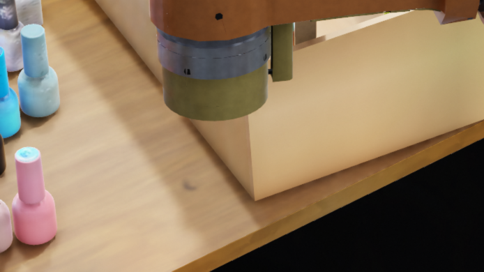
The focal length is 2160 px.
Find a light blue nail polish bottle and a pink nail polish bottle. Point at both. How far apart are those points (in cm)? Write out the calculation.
Light blue nail polish bottle: pixel (36, 93), depth: about 168.6 cm
Pink nail polish bottle: pixel (34, 227), depth: about 157.2 cm
Offset across the image: about 9.7 cm
Depth offset = 168.6 - 157.2 = 11.4 cm
Distance = sqrt(offset across the image^2 + depth offset^2) = sqrt(9.7^2 + 11.4^2) = 15.0 cm
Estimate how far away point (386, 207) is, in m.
2.24
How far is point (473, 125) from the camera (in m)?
1.69
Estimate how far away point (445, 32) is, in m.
1.62
